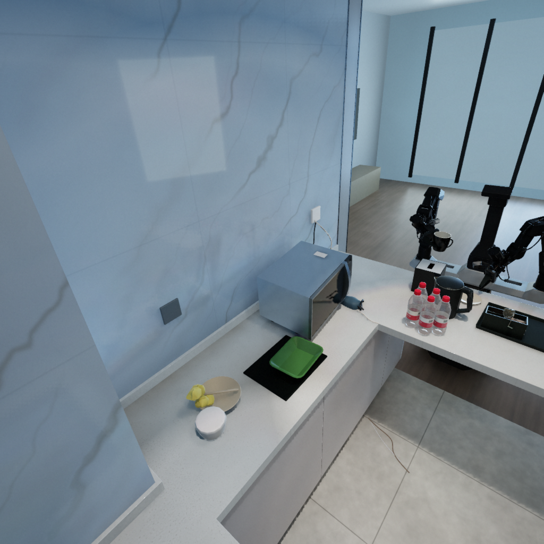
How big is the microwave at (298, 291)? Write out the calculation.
Physical span: about 47.2 cm
Opposite edges: (282, 326), (321, 246)
Span in the image = sqrt((321 - 282)^2 + (326 - 246)^2) = 89 px
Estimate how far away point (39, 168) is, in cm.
87.5
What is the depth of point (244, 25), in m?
1.233
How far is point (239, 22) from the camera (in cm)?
121.5
